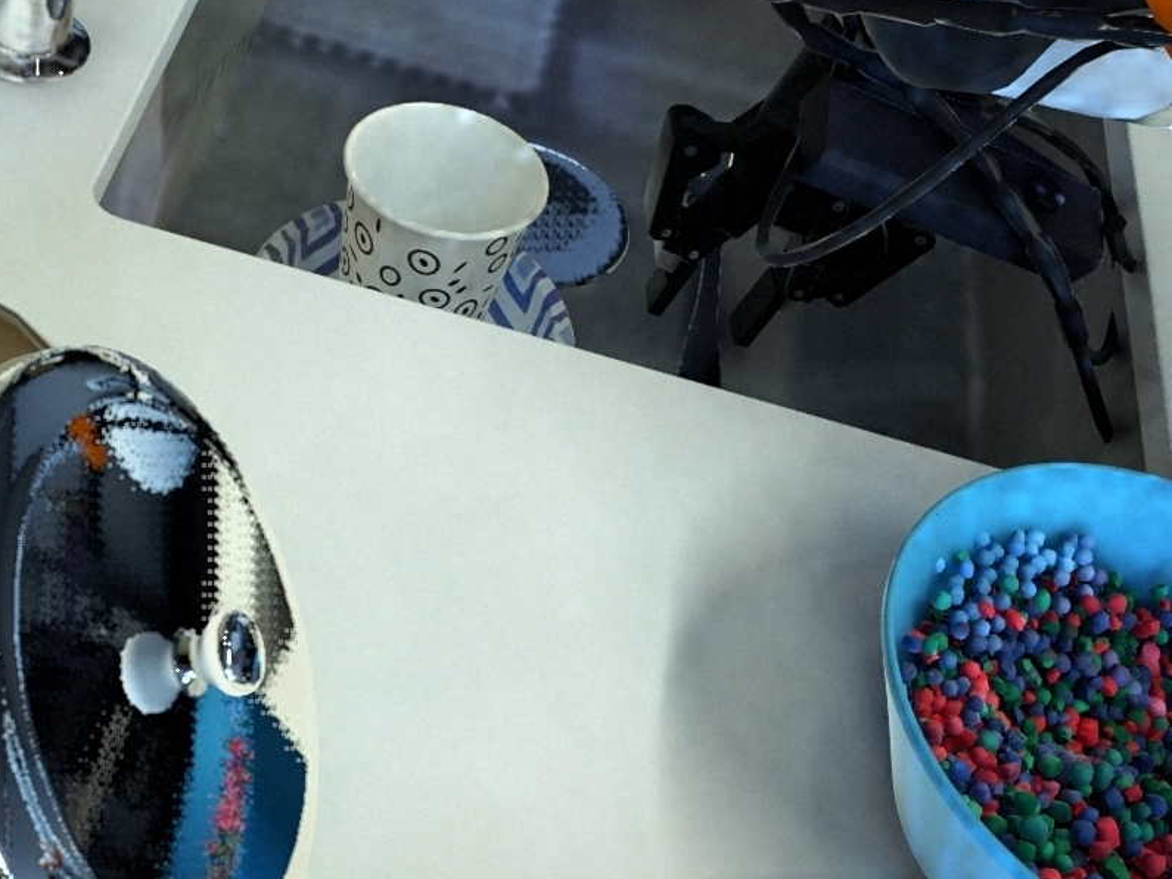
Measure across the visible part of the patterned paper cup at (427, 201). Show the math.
True size ≈ 7.6 cm
Edge pixels: (348, 179), (526, 229)
Size in the image = √((526 - 348)² + (229 - 179)²) = 185 px
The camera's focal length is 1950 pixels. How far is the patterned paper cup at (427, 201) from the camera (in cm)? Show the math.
Distance = focal length × true size / size in the image = 1950 × 7.6 / 185 = 80.1 cm
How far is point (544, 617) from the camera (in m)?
0.600
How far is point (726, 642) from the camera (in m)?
0.608
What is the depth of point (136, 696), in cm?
34.9
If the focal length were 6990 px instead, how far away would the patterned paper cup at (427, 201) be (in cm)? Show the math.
Distance = focal length × true size / size in the image = 6990 × 7.6 / 185 = 287.2 cm
